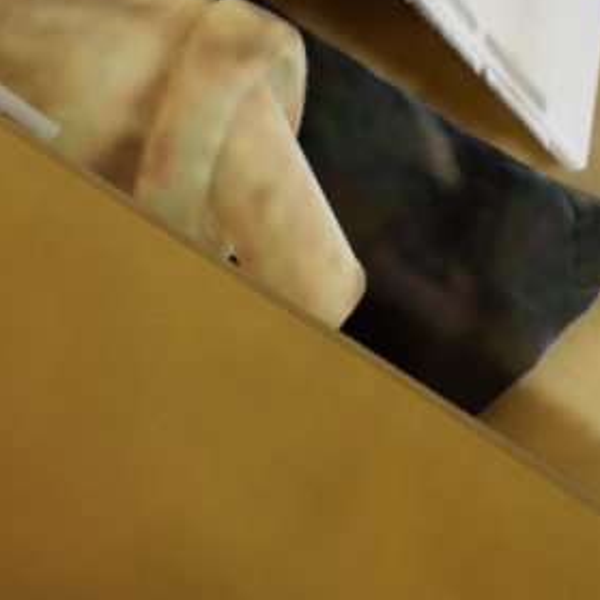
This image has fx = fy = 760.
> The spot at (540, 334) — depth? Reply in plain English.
Roughly 0.326 metres.
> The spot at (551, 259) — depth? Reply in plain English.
Roughly 0.338 metres.
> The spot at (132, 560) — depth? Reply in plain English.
Roughly 0.087 metres.
